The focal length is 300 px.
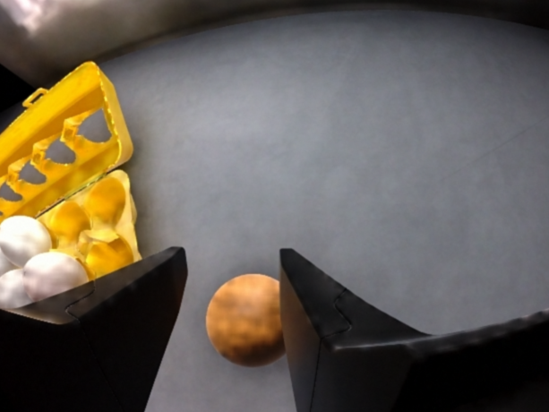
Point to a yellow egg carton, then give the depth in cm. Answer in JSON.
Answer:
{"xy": [111, 208], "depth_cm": 20.5}

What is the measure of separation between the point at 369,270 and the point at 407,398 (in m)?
0.145

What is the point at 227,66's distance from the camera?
0.239 metres

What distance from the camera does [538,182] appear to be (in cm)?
14.6

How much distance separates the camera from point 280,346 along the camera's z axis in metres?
0.113

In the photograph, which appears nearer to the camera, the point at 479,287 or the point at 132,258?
the point at 479,287

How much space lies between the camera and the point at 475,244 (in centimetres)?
14.6

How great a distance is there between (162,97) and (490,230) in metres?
0.275

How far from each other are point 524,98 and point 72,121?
368mm

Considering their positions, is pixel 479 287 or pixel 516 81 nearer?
pixel 479 287

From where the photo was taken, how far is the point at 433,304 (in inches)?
5.53

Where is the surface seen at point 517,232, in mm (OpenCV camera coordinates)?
(149, 16, 140)

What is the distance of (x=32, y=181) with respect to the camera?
257 millimetres

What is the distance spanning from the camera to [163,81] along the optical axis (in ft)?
0.830

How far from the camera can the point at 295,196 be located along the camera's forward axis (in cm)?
18.1

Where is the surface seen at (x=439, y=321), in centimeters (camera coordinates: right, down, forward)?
(9.0, 6.3, 13.6)

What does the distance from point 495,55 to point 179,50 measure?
30.5cm

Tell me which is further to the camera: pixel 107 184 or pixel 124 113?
pixel 124 113
